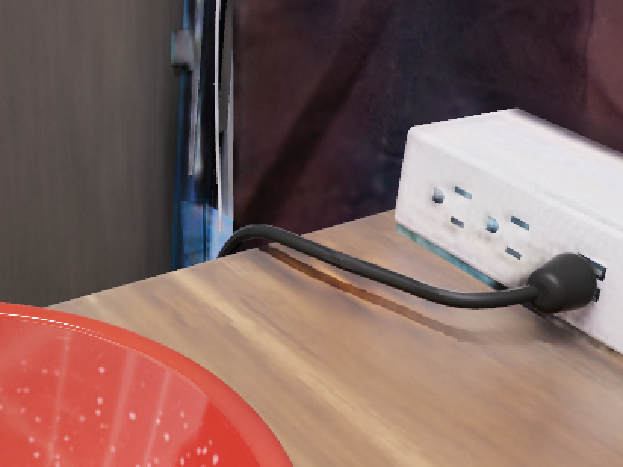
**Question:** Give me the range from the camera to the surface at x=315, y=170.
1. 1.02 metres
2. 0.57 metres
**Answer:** 2

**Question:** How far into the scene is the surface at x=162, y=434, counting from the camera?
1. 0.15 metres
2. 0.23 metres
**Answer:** 2

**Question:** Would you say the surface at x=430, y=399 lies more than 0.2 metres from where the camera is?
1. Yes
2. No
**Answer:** 1

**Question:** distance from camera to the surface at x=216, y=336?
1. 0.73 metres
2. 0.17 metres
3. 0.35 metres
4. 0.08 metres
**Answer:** 3

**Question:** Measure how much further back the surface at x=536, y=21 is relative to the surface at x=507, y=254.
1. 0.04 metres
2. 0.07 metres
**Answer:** 2

